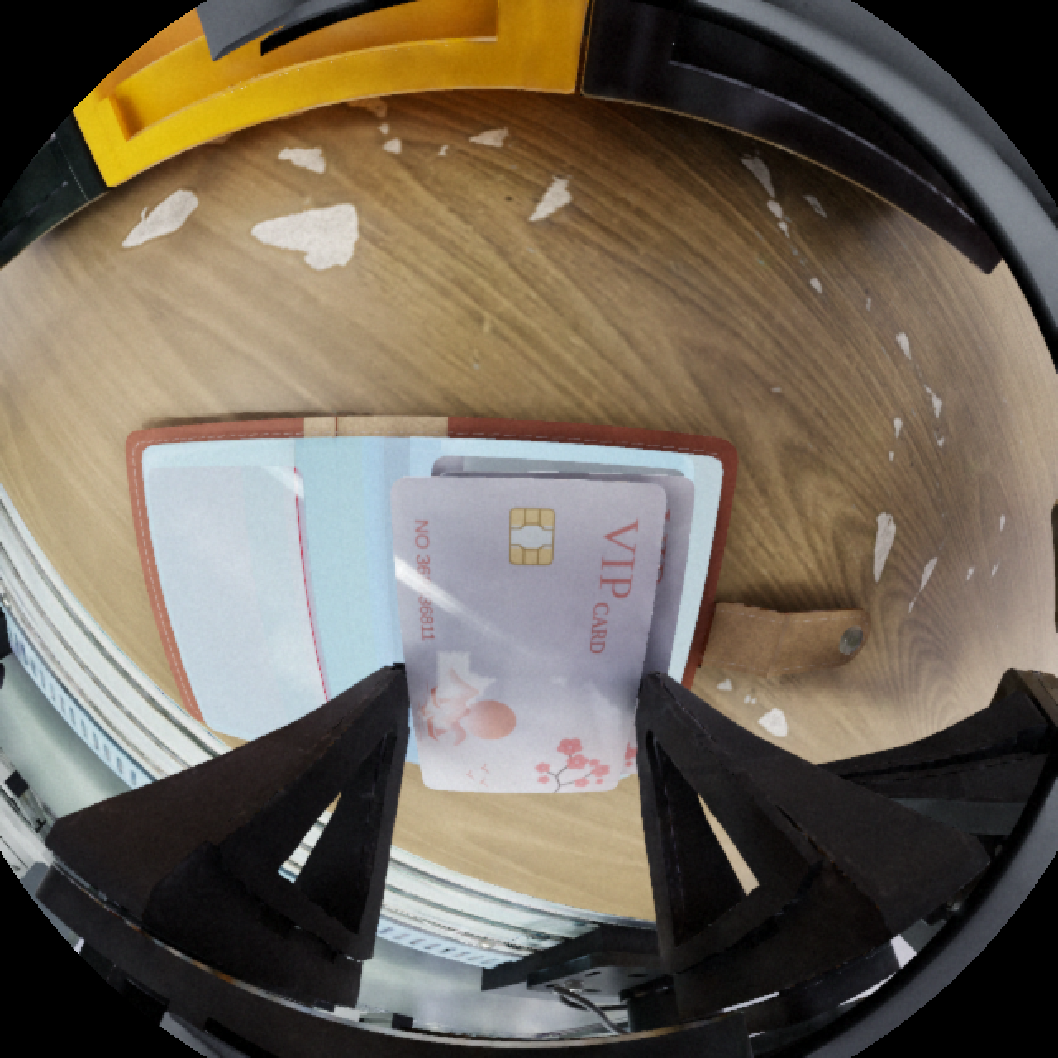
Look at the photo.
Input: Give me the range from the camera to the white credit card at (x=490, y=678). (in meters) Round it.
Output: 0.09 meters
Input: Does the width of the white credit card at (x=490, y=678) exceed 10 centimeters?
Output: No
